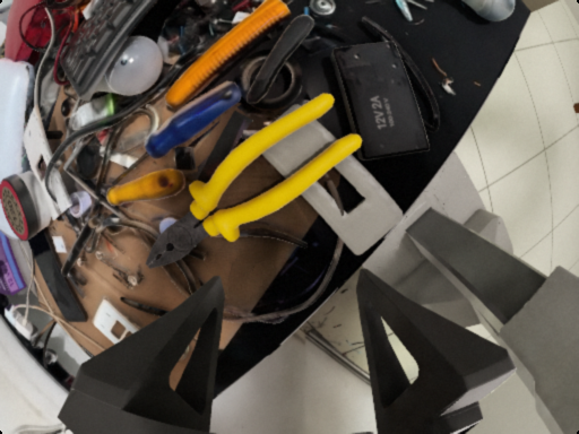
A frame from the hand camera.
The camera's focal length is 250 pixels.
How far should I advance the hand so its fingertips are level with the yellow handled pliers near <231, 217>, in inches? roughly 3.1 inches
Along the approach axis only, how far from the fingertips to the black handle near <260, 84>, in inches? roughly 4.3 inches
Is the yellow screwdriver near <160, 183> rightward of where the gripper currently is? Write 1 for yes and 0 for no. 0
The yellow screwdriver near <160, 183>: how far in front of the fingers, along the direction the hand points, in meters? roughly 0.094 meters
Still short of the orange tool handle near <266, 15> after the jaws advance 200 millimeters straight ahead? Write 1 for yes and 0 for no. 0
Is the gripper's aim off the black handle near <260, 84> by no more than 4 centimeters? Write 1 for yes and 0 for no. 0
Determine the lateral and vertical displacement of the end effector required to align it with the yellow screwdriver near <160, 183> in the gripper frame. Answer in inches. left: 4.2 inches; up: 0.6 inches
